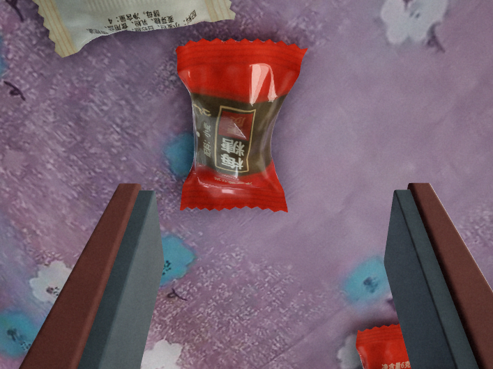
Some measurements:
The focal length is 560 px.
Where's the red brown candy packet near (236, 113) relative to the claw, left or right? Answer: Left.
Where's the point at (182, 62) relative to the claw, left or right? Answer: Left.
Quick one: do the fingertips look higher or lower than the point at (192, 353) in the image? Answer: Higher.
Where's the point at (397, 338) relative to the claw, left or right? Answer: Right.
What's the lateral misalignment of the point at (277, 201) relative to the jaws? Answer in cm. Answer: 0.2 cm to the right.
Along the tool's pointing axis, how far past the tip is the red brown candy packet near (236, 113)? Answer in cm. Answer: About 5.7 cm.
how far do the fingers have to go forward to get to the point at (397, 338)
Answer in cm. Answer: About 7.0 cm.
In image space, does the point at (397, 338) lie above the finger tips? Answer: No.
